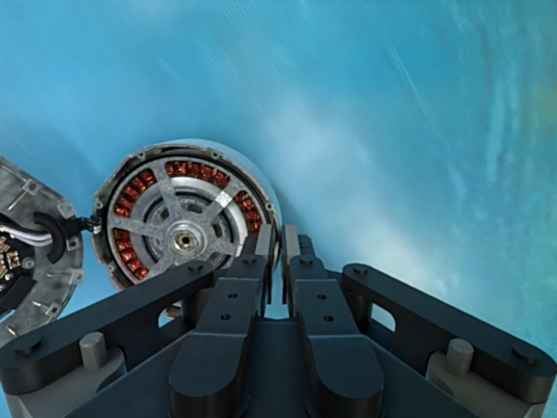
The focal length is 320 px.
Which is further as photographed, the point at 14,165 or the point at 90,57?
the point at 90,57

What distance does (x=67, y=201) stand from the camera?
14.9 centimetres

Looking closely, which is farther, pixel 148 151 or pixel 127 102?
pixel 127 102

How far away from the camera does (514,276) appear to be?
0.708 feet

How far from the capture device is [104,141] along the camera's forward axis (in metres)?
0.184

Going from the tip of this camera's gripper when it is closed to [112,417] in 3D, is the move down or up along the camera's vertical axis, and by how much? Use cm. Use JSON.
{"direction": "down", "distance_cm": 1.8}

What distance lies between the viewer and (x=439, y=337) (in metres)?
0.082

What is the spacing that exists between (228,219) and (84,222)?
0.071 meters

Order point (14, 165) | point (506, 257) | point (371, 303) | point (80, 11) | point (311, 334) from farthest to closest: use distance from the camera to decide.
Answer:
1. point (506, 257)
2. point (80, 11)
3. point (14, 165)
4. point (371, 303)
5. point (311, 334)

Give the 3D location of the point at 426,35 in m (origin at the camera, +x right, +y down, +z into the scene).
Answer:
(0.079, -0.093, 0.170)

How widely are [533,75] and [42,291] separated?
0.914ft

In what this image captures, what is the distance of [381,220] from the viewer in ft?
0.663

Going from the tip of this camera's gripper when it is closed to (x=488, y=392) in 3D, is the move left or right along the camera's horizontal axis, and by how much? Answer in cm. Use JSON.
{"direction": "right", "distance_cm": 4.8}

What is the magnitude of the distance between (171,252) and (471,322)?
0.133 meters

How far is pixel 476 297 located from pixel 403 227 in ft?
0.252

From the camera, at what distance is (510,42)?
0.565 ft

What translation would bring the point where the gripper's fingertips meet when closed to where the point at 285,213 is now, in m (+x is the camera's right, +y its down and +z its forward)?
(0.005, -0.016, 0.046)

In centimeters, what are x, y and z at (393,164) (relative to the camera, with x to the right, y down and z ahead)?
(6.9, -2.7, 19.1)

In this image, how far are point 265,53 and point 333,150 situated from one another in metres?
0.065

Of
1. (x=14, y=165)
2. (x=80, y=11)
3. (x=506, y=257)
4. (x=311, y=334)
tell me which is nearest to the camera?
(x=311, y=334)

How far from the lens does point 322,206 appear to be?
7.81 inches

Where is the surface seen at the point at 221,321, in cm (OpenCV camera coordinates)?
(-1.3, 2.6, 7.4)

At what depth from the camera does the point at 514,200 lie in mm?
199

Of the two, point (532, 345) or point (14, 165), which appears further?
point (14, 165)

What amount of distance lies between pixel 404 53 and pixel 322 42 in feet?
0.149

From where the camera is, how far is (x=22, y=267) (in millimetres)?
144

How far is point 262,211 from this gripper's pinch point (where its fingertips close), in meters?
0.019
